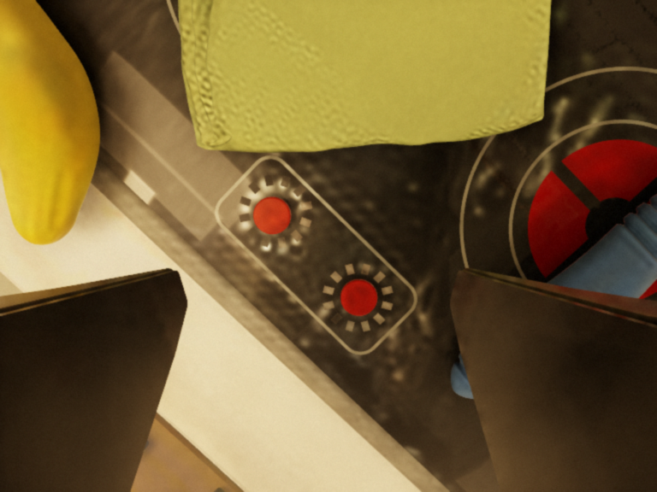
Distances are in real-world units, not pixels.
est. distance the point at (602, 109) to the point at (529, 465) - 115 mm
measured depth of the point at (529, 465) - 75 mm
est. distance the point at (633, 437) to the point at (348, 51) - 120 mm
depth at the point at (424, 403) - 165 mm
